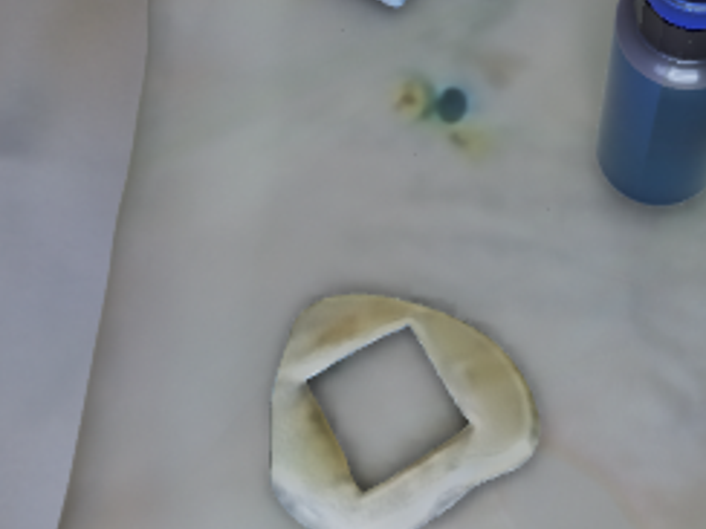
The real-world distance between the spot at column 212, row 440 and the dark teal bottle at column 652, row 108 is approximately 0.35 m.
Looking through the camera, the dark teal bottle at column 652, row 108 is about 1.33 m away.
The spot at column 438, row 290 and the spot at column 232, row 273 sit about 0.14 m from each other.
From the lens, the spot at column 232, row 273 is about 1.47 m away.
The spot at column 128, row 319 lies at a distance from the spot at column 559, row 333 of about 0.28 m.
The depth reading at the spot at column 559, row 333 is 1.45 m.
